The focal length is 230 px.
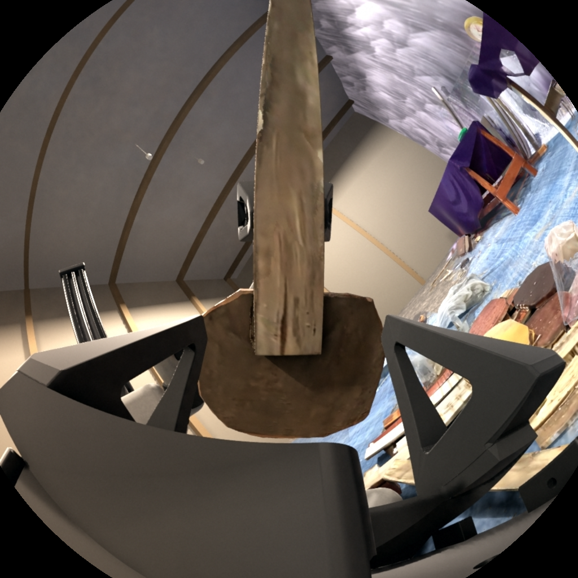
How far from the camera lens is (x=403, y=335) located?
8.3 cm

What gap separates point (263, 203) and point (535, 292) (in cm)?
78.3

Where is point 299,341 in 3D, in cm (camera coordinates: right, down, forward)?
(0.9, 4.4, 19.4)

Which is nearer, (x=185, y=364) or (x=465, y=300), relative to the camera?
(x=185, y=364)

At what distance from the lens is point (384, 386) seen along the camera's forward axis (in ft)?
4.430

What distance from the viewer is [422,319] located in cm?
163.4

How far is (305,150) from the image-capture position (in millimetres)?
170

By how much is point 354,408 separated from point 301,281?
0.152 meters

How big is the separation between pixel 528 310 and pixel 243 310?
0.779 meters

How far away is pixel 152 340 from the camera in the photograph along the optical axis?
6.0cm

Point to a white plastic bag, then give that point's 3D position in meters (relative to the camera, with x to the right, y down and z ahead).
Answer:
(447, 315), at (0.752, 0.127, 0.928)

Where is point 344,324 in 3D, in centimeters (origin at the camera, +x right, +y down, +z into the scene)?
(5.0, 3.2, 20.7)

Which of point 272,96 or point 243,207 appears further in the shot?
point 243,207

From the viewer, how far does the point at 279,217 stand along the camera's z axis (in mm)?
178

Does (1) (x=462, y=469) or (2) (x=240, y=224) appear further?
(2) (x=240, y=224)

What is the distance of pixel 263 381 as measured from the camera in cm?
21.0

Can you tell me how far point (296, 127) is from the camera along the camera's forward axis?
0.545ft

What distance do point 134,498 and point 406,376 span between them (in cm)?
9.5
